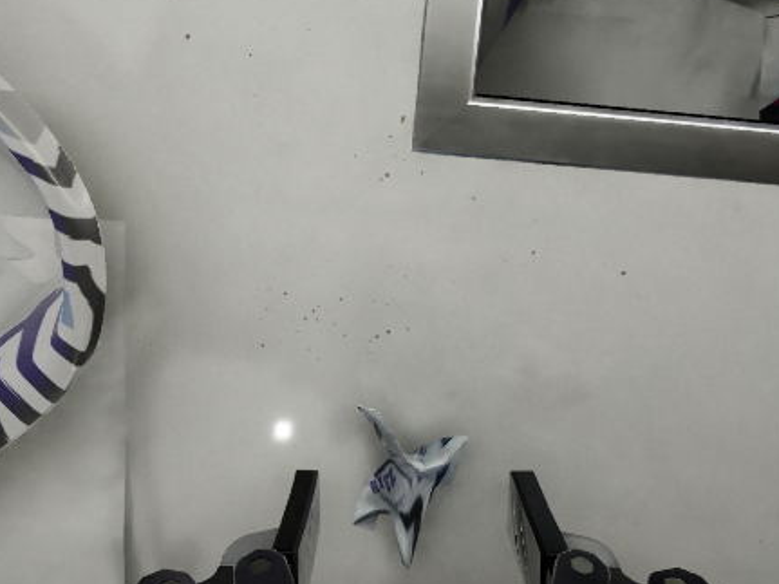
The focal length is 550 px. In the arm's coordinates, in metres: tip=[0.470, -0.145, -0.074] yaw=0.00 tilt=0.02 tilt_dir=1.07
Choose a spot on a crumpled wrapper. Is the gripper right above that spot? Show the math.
Crumpled wrapper: at (400, 474)
Where the gripper would land: (413, 471)
Gap right in the picture ≈ -0.004 m
Gap up in the picture ≈ -0.004 m
Picture right, in the arm's axes = (cos(yaw), sin(yaw)) = (cos(0.00), sin(0.00)) = (1.000, 0.000)
Picture up, in the arm's axes = (-sin(yaw), cos(yaw)) = (0.000, 1.000)
Move = gap right × picture right + gap up × picture up = -0.004 × (1.000, 0.000) + (-0.004) × (0.000, 1.000) = (-0.004, -0.004) m
New position = tip + move = (0.470, -0.145) + (-0.004, -0.004) = (0.466, -0.149) m
Length of the move = √((-0.004)² + (-0.004)²) = 0.006 m
Lined up (within 0.02 m)? 0.006 < 0.02, so yes
